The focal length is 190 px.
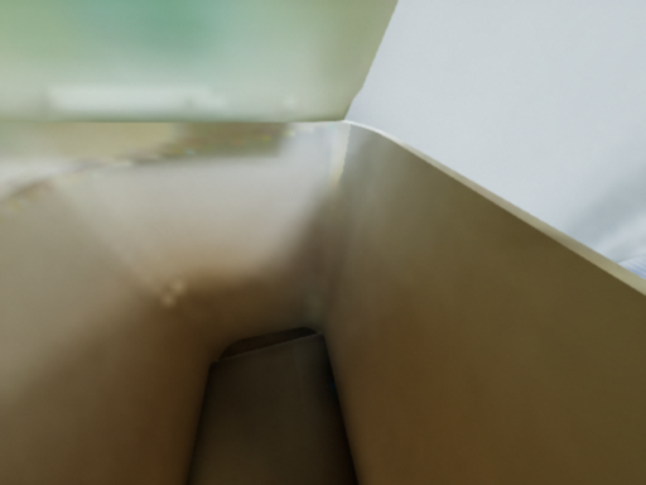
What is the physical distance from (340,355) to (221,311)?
71mm

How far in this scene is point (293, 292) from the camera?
0.381 ft

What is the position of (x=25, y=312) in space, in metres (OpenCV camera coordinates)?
(-0.060, 0.014, 0.038)

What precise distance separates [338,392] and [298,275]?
0.07 meters

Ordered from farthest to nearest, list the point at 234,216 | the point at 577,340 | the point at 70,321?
the point at 234,216
the point at 70,321
the point at 577,340

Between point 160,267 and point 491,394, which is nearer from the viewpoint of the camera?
point 491,394

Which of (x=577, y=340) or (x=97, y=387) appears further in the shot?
(x=97, y=387)

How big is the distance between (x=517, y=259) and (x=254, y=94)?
41 mm

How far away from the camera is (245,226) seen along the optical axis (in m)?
0.08

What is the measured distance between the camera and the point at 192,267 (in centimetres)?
8.3

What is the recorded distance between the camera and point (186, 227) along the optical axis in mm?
71

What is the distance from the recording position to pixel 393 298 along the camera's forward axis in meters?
0.05

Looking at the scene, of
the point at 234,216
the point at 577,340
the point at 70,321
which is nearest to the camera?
the point at 577,340

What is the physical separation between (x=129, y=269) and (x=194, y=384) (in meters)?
0.07

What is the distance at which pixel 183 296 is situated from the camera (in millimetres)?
88

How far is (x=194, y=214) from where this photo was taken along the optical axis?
0.07 m

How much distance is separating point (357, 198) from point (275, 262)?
0.05m

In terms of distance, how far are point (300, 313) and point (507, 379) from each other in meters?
0.12

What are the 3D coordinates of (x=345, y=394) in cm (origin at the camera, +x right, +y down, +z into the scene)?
(1.2, 7.9, 10.0)

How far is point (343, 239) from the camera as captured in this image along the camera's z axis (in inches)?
3.15

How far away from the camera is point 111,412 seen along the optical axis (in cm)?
5.4

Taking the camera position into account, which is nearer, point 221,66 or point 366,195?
point 221,66

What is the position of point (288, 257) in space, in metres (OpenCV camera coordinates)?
(-0.017, 0.007, 0.095)
